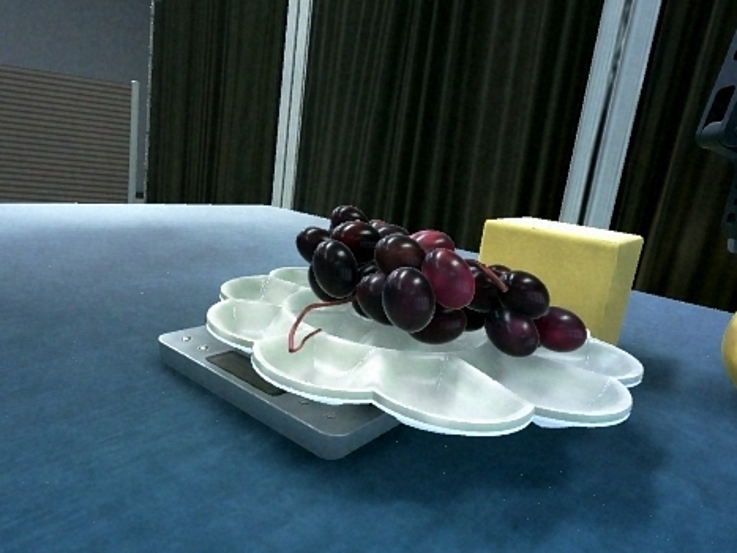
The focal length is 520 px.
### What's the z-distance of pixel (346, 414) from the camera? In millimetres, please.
I'd say 177 millimeters.

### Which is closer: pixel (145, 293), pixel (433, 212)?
Looks like pixel (145, 293).

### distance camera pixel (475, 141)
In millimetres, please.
717 millimeters, roughly.

